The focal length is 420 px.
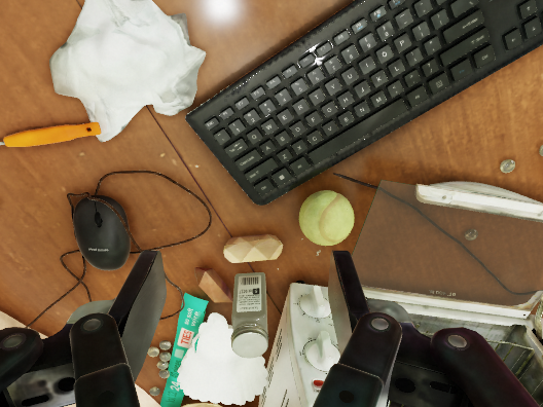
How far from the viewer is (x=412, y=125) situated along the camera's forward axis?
471 mm

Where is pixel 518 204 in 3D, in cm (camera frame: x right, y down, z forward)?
(28.1, 0.1, 47.8)

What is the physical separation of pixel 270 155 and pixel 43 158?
25.7 centimetres

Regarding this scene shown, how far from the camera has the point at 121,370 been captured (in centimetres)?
9.3

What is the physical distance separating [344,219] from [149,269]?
1.129ft

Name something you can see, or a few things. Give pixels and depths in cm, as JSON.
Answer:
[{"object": "grey jar", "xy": [248, 299], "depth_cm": 51.8}, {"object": "tan faceted block", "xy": [243, 253], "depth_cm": 51.8}, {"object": "black keyboard", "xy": [501, 19], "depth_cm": 40.4}, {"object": "white fluted paper filter", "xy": [209, 370], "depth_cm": 64.3}, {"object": "orange-handled spatula", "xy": [59, 135], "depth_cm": 44.9}, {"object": "yellow tennis ball", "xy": [330, 223], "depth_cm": 45.9}]

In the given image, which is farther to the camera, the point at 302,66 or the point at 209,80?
the point at 209,80

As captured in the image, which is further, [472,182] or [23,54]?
[472,182]

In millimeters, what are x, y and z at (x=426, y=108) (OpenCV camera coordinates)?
(165, -101, 449)

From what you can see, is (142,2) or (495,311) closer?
(142,2)

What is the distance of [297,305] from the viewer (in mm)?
511

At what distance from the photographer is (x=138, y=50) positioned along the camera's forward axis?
0.414 meters

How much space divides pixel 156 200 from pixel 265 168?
14.3 cm

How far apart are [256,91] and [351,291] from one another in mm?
323

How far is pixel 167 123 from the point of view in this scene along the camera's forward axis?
0.460m

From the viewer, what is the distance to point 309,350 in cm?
44.8

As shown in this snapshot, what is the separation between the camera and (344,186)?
1.661ft

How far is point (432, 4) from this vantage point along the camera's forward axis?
39.2cm
